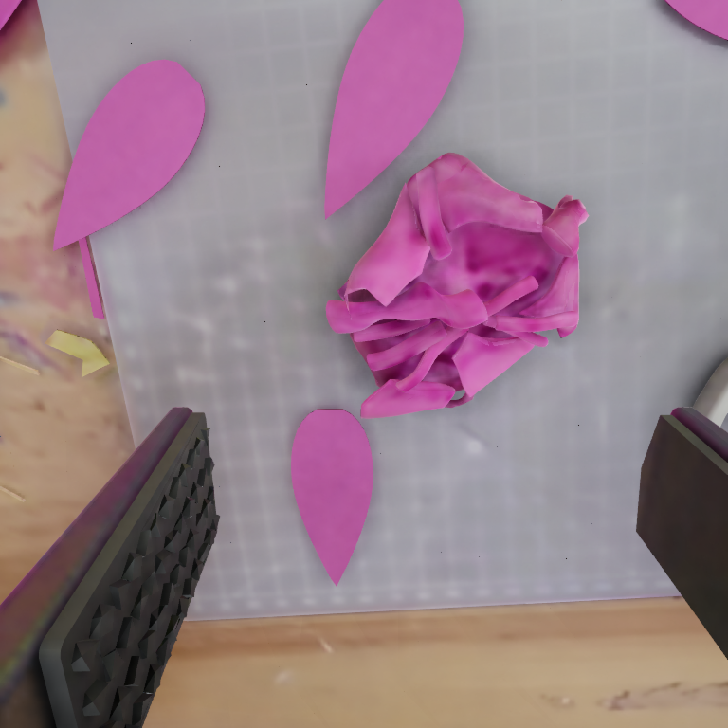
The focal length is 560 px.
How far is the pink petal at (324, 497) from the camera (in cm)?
18.7
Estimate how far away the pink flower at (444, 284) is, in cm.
13.0
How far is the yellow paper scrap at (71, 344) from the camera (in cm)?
16.7
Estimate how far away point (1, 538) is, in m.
0.199
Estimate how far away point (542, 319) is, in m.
0.133
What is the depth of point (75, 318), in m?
0.175
